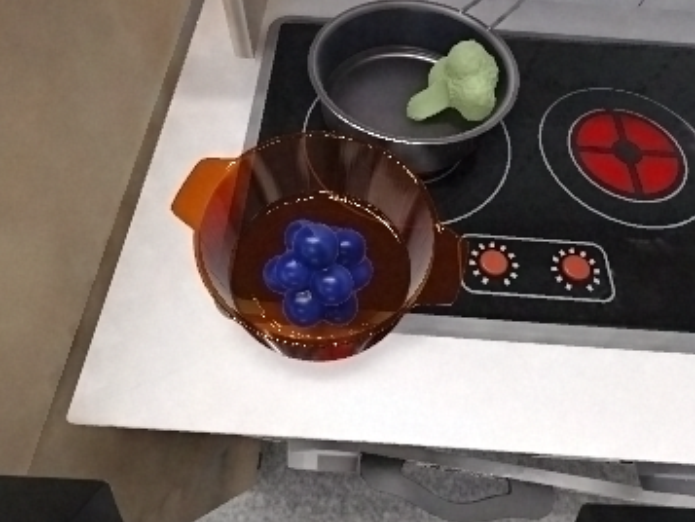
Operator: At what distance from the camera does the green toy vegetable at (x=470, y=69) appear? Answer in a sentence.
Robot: From where the picture was taken, the green toy vegetable at (x=470, y=69) is about 0.189 meters away.
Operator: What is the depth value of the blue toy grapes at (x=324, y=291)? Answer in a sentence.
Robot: Looking through the camera, the blue toy grapes at (x=324, y=291) are about 0.143 meters away.
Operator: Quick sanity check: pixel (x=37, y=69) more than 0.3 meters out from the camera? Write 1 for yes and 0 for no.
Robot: 0
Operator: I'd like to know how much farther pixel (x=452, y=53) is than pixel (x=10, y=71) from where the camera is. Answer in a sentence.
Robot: The depth of pixel (x=452, y=53) exceeds that of pixel (x=10, y=71) by 0.067 meters.
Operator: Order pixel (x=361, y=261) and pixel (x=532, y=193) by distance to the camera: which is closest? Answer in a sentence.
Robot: Of the two, pixel (x=361, y=261) and pixel (x=532, y=193), the one nearest the camera is pixel (x=361, y=261).
